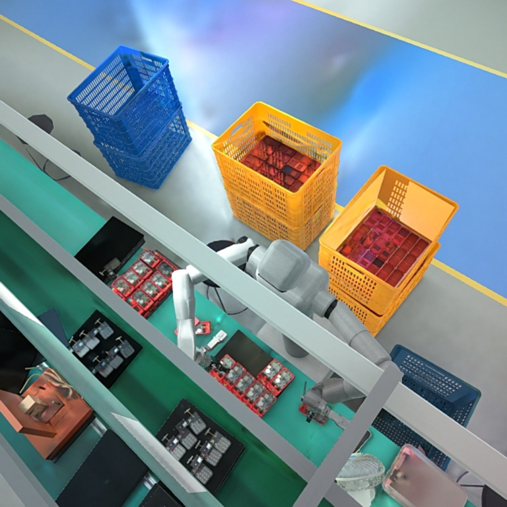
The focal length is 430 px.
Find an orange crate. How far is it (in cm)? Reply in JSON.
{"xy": [377, 305], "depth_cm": 231.7}
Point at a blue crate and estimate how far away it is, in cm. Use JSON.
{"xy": [465, 391], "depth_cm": 224.1}
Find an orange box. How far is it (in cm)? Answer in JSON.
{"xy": [43, 402], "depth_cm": 188.1}
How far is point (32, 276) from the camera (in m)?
2.387
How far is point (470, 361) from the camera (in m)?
2.601
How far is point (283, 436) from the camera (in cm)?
183.7
